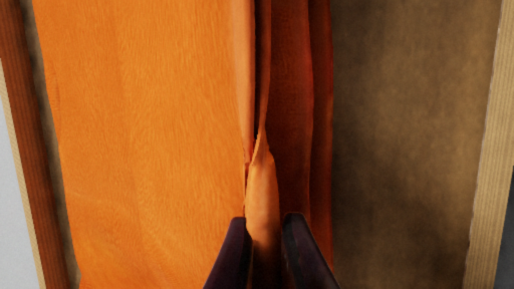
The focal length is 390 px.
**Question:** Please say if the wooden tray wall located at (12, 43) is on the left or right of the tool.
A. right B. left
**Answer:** B.

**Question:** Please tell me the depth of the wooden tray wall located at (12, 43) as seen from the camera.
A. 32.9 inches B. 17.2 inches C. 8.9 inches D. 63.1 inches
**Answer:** C.

